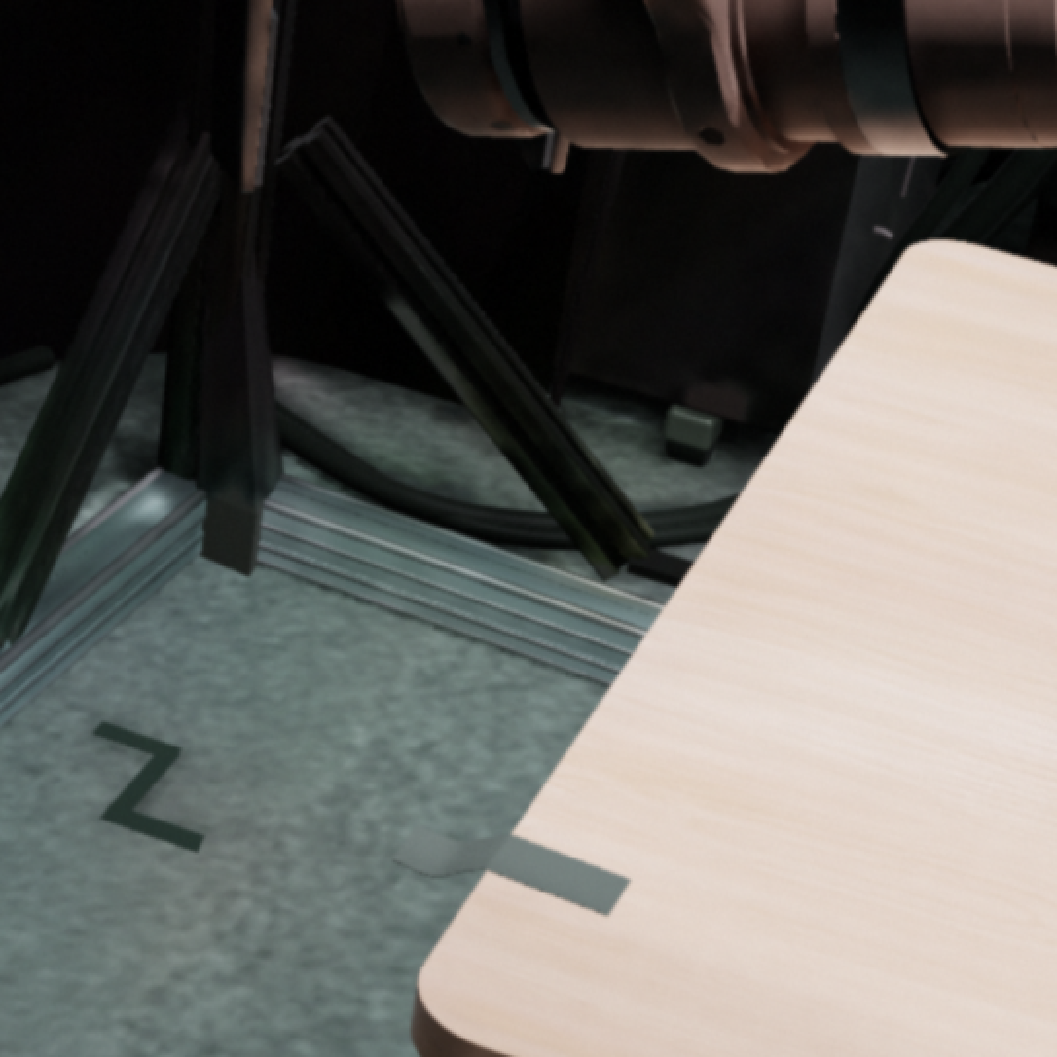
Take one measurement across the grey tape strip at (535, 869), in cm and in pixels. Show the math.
Physical span ≈ 6.6 cm
Edges: (405, 841), (624, 889)
Apparent span = √((624 − 405)² + (889 − 841)²) = 224 px
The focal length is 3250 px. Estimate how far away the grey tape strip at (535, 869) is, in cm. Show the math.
Distance from the camera = focal length × physical span ÷ apparent span = 3250 × 6.6 ÷ 224 = 95.8 cm
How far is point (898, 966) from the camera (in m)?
0.905
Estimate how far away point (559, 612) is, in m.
2.239
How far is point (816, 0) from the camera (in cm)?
61.0
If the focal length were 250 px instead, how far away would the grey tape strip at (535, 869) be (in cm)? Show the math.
Distance from the camera = focal length × physical span ÷ apparent span = 250 × 6.6 ÷ 224 = 7.4 cm
